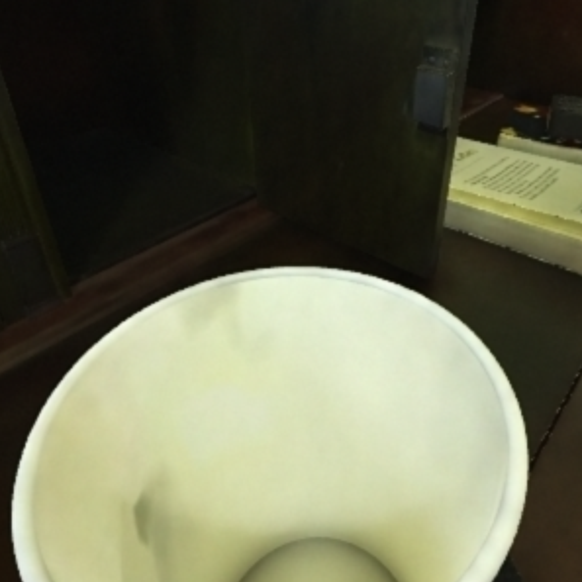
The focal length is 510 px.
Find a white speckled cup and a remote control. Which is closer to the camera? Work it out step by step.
White speckled cup: pixel (198, 510), depth ~ 14.4 cm
Remote control: pixel (565, 116), depth ~ 42.8 cm
Compare the depths: 14.4 < 42.8
Closer: white speckled cup
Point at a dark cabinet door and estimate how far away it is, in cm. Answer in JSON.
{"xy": [369, 173], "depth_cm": 30.3}
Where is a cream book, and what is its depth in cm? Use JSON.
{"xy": [508, 191], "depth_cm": 36.5}
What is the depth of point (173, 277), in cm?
31.7
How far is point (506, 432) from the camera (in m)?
0.086
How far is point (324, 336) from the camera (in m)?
0.137
